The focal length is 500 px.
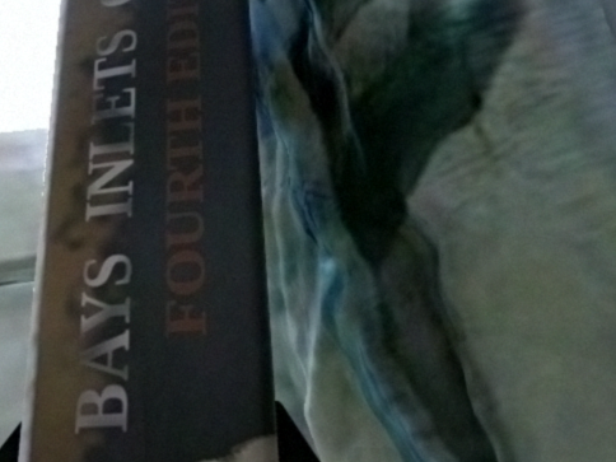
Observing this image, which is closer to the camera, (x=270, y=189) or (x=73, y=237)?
(x=73, y=237)

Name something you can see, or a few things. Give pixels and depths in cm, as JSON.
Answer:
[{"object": "book", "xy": [168, 320], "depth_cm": 9.5}]

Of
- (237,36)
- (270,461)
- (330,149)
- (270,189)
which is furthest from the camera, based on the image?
(270,189)

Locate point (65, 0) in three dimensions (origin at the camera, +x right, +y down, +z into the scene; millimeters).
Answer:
(-68, -63, 137)

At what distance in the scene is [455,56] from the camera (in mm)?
187

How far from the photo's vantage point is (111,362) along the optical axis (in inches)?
3.60

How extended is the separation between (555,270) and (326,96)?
114 millimetres

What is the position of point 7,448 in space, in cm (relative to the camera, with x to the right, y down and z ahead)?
(-6.6, 4.8, 9.3)

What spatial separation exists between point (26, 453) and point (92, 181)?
62 millimetres

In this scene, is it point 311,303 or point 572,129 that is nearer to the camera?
point 572,129

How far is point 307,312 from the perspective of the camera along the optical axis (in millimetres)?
270

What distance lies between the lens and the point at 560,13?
0.638 ft

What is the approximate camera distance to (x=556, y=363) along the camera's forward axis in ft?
0.531

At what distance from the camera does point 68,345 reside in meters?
0.093

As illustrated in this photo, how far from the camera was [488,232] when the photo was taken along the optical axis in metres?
0.171

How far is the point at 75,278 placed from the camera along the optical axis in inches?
3.91

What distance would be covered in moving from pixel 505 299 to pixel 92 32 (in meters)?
0.140
